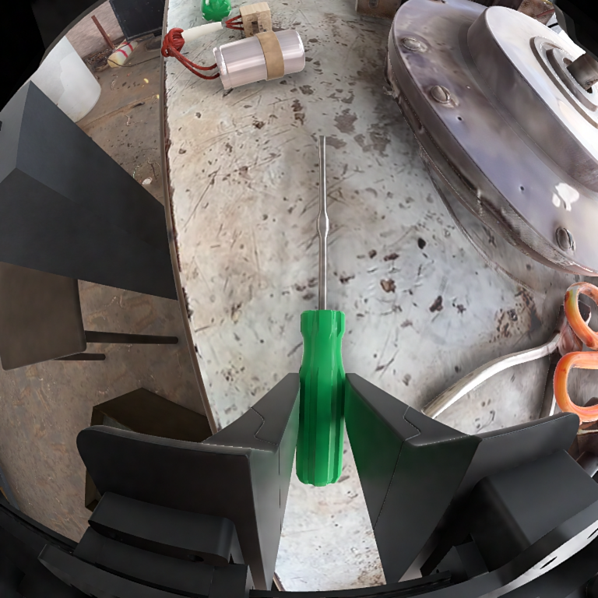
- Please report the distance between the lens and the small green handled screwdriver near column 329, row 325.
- 3.9 inches
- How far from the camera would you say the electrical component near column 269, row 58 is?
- 4.7 inches
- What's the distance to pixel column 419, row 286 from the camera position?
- 5.3 inches
